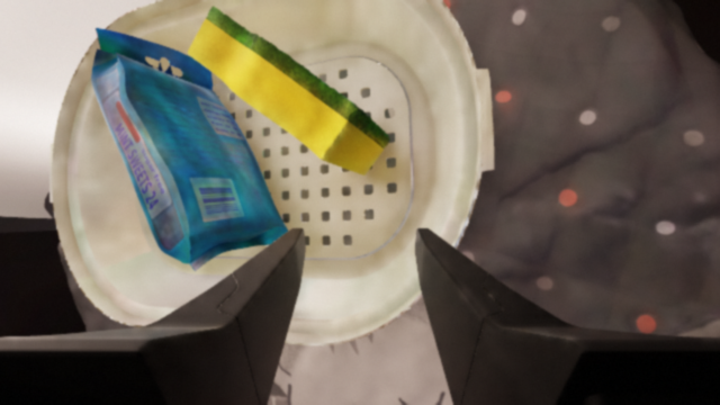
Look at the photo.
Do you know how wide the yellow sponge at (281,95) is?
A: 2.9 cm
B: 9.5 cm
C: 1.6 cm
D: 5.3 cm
A
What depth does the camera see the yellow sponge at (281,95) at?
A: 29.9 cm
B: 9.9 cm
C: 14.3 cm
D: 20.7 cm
C
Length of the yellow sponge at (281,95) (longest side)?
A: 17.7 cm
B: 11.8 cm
B
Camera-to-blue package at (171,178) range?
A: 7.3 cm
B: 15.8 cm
B
